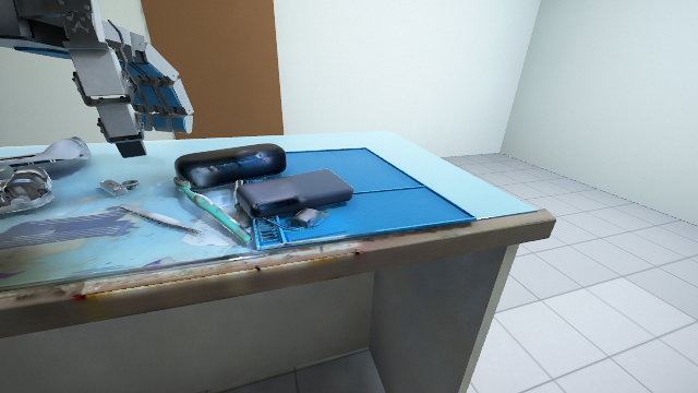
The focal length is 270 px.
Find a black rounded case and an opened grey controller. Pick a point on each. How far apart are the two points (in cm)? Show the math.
Black rounded case: pixel (262, 164), depth: about 39.2 cm
Opened grey controller: pixel (23, 195), depth: about 30.7 cm
Difference in the image plane: about 24.5 cm
Depth difference = 39.2 - 30.7 = 8.5 cm
Distance = sqrt(difference in the image plane^2 + depth difference^2) = sqrt(24.5^2 + 8.5^2) = 25.9 cm
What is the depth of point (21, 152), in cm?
50.3
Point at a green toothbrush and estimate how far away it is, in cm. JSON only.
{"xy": [225, 219], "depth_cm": 28.6}
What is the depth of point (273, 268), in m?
0.253
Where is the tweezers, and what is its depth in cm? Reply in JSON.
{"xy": [145, 213], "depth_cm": 30.8}
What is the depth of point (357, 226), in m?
0.296
